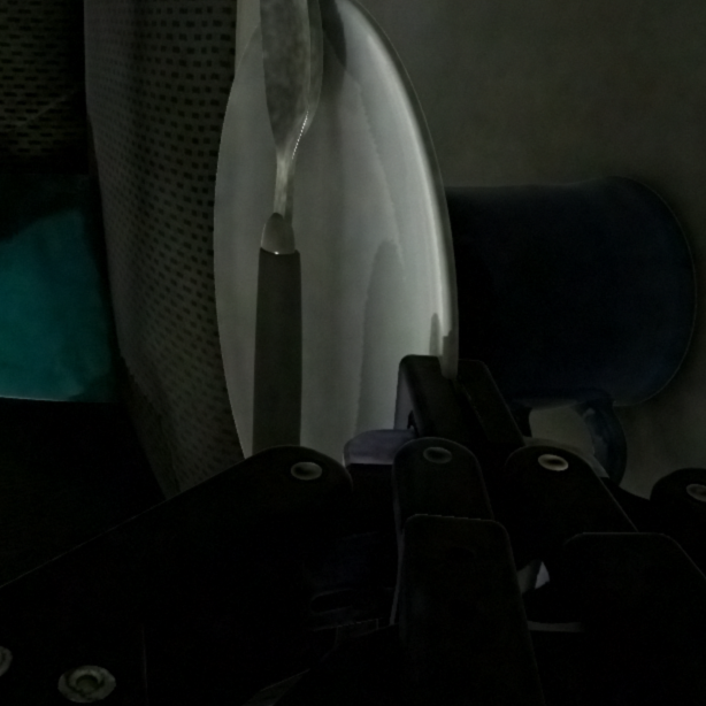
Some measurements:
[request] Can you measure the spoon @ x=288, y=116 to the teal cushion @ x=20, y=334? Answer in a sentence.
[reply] The distance of the spoon @ x=288, y=116 from the teal cushion @ x=20, y=334 is about 807 mm.
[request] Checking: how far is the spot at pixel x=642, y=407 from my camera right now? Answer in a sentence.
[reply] Relative to the camera, the spot at pixel x=642, y=407 sits at a depth of 251 mm.
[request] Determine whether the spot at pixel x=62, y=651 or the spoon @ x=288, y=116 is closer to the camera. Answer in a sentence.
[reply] Comparing how far the spot at pixel x=62, y=651 and the spoon @ x=288, y=116 are from the camera, the nearer is the spot at pixel x=62, y=651.
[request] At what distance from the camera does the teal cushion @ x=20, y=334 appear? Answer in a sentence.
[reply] The distance from the camera to the teal cushion @ x=20, y=334 is 943 mm.
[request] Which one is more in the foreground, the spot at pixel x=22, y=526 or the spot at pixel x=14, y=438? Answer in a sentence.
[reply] Weighing the spot at pixel x=22, y=526 against the spot at pixel x=14, y=438 for camera distance, the nearer is the spot at pixel x=22, y=526.
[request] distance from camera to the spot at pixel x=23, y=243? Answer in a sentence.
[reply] The spot at pixel x=23, y=243 sits 946 mm from the camera.
